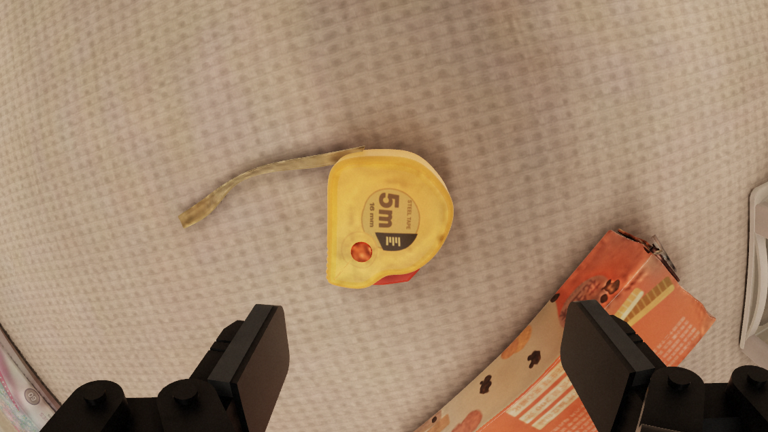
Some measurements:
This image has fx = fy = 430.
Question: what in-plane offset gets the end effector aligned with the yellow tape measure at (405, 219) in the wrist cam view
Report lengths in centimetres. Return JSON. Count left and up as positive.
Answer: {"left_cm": 0.5, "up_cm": 0.1}

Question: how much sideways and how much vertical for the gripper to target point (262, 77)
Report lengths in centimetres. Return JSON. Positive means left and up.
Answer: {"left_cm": 8.9, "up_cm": 7.5}

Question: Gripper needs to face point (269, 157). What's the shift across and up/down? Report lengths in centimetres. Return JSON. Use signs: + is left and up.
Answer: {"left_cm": 8.6, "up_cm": 2.7}

